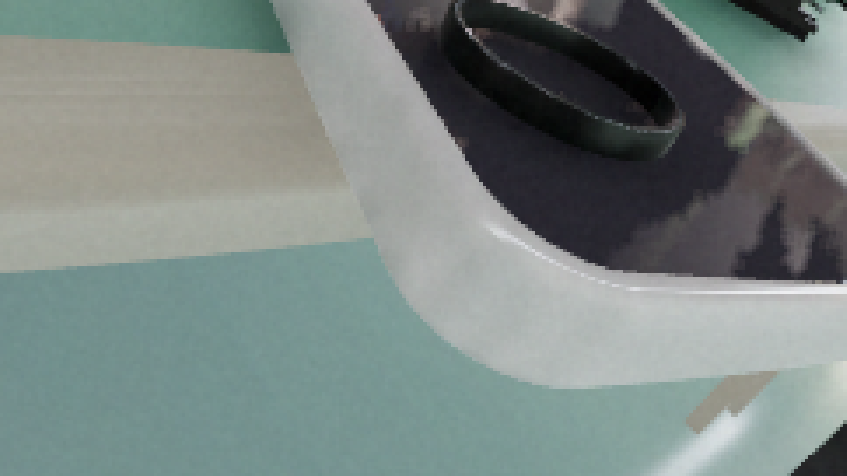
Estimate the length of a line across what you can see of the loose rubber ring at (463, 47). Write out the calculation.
Physical span ≈ 2.5 cm
Edges: (441, 21), (674, 137)
Span in pixels = √((674 − 441)² + (137 − 21)²) = 260 px
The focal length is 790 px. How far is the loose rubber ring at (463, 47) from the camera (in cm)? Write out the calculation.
Distance from the camera = focal length × physical span ÷ span in pixels = 790 × 2.5 ÷ 260 = 7.6 cm
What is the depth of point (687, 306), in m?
0.054
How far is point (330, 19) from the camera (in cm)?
7.4
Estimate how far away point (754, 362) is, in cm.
6.7
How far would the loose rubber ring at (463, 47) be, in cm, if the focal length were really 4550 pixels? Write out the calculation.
Distance from the camera = focal length × physical span ÷ span in pixels = 4550 × 2.5 ÷ 260 = 43.8 cm
